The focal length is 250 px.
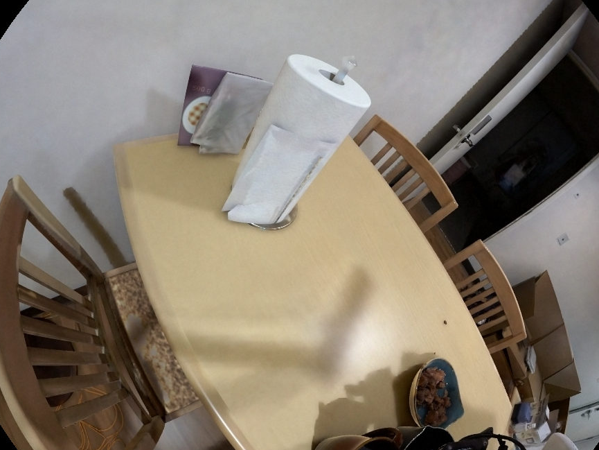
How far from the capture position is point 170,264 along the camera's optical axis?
1.175ft

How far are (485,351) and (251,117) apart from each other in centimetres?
96.9

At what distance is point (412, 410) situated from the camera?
14.48 inches

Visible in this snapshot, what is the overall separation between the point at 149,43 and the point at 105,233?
23.18 inches

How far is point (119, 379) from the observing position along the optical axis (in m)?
0.390

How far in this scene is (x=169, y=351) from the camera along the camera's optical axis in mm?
536

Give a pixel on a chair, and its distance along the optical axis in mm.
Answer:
[117,298], 536 mm

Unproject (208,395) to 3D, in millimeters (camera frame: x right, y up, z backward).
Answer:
(-131, -240, -279)

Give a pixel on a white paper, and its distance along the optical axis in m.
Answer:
(296,159), 0.354 m

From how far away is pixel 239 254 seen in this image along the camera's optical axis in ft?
1.399

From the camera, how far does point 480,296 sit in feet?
2.550

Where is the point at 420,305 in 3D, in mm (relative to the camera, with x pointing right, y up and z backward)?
(310, -204, -561)

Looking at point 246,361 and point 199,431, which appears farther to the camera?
point 199,431

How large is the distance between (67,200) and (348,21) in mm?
821

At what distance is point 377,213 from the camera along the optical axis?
26.58 inches

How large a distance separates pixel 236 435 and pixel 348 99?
484 millimetres

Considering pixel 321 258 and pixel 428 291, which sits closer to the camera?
pixel 321 258

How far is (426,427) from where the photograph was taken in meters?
0.292

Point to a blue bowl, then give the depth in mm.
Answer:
[452, 412], 389 mm

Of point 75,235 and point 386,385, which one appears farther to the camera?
point 75,235

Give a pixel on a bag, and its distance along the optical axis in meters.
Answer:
(225, 114), 0.433 meters
